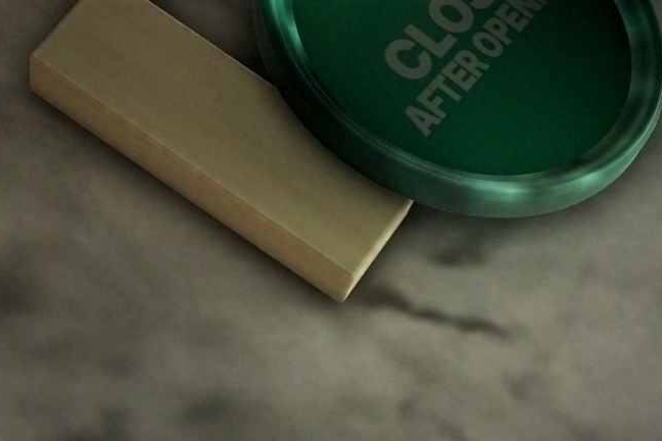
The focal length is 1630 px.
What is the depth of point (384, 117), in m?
0.313
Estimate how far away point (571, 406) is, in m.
0.315
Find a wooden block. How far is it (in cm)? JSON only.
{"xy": [100, 69], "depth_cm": 31.1}
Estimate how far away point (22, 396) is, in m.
0.299
